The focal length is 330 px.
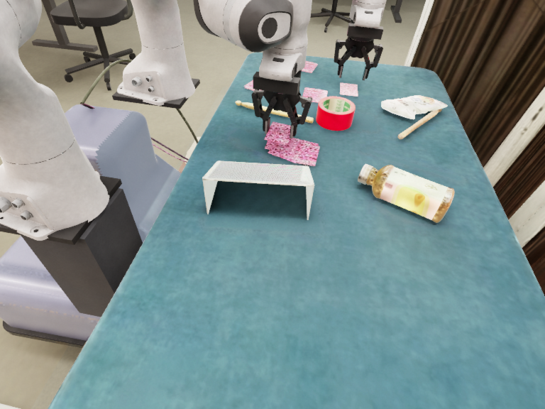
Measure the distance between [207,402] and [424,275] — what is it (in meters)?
0.400

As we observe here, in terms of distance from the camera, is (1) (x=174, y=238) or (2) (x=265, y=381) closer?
(2) (x=265, y=381)

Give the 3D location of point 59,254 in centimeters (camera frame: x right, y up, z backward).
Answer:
(-42.2, -9.9, -65.6)

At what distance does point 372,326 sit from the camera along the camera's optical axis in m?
0.505

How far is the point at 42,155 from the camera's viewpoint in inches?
20.29

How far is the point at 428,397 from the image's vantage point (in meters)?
0.439

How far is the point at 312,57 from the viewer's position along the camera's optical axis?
125.4cm

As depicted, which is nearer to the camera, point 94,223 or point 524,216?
point 94,223

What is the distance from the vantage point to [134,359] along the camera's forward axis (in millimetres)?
456

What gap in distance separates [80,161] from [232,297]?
357 millimetres

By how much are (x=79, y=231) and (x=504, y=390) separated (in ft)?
2.324

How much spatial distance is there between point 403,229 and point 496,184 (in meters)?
0.931

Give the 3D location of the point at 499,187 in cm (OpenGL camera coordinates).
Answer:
(85.6, 6.5, -124.8)

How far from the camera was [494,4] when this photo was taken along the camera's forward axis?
104.8cm

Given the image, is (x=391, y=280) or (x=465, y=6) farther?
(x=465, y=6)

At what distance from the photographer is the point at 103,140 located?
76.4cm

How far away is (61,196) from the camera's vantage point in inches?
22.43
